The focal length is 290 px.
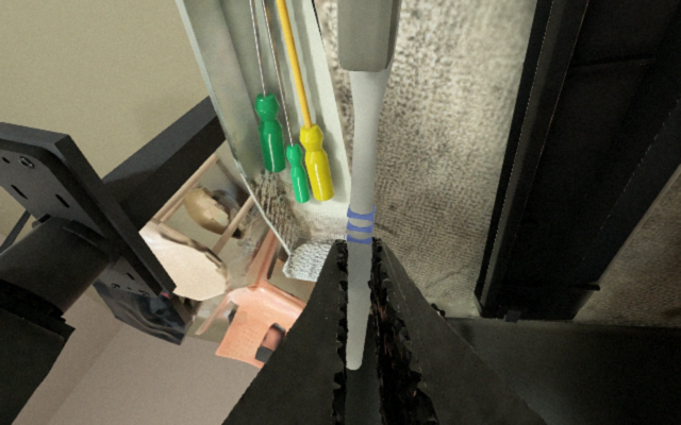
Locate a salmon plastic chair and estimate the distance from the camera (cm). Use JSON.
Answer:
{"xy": [264, 324], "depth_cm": 151.9}

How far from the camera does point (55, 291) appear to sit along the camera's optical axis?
8.72 inches

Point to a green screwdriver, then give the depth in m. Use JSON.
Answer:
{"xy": [276, 140], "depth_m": 0.269}

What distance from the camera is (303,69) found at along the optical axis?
0.771ft

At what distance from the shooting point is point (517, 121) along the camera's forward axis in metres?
0.112

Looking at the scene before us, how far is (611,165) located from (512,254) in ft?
0.197

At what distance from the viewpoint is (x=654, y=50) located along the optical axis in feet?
0.261

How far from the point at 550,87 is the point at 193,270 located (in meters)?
1.130

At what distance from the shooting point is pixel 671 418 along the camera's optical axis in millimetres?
158

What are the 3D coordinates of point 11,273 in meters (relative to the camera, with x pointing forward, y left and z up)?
(0.207, 0.238, -0.044)

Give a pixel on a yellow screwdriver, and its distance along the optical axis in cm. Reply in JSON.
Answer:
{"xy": [317, 153], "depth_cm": 27.0}

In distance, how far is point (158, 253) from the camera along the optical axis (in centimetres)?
100.1

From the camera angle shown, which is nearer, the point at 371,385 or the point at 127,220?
the point at 371,385

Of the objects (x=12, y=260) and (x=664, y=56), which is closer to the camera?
(x=664, y=56)

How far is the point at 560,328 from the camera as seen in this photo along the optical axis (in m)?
0.204

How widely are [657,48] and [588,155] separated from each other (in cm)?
3.5

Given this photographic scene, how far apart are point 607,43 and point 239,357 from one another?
1.570 m

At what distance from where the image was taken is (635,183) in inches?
3.83

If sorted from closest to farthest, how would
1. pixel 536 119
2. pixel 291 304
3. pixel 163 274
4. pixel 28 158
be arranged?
pixel 536 119, pixel 28 158, pixel 163 274, pixel 291 304

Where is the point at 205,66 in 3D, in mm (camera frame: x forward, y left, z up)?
(206, 97, 105)
